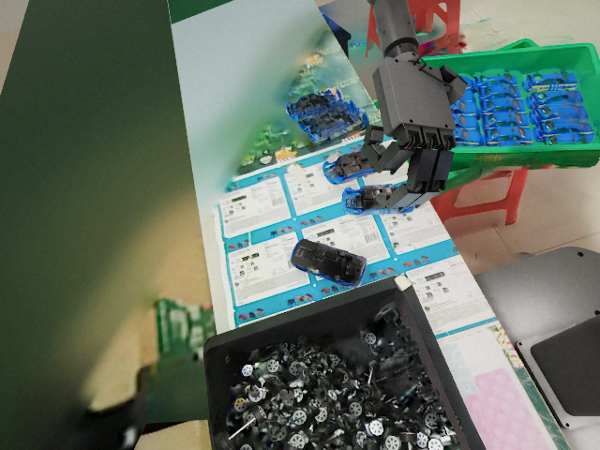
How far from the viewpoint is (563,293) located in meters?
0.791

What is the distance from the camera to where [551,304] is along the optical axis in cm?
78.6

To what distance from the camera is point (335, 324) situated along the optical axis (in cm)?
52.5

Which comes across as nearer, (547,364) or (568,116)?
(547,364)

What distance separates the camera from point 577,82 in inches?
37.28

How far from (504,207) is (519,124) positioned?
40.8cm

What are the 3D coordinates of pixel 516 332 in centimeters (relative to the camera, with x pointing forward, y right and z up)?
(77.3, 49.1, -24.4)

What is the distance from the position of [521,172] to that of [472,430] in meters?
0.964

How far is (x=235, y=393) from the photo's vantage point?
471mm

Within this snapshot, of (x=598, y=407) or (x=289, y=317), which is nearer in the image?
(x=289, y=317)

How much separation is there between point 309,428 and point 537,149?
0.798 meters

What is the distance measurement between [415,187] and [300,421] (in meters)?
0.331

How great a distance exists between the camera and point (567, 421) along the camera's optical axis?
67.0cm

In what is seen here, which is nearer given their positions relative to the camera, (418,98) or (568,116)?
(418,98)

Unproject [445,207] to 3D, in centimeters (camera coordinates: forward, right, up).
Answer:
(120.7, 51.7, 6.2)

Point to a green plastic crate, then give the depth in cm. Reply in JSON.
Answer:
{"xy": [583, 63], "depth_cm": 94.0}

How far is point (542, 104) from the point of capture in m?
0.924

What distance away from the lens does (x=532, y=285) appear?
813mm
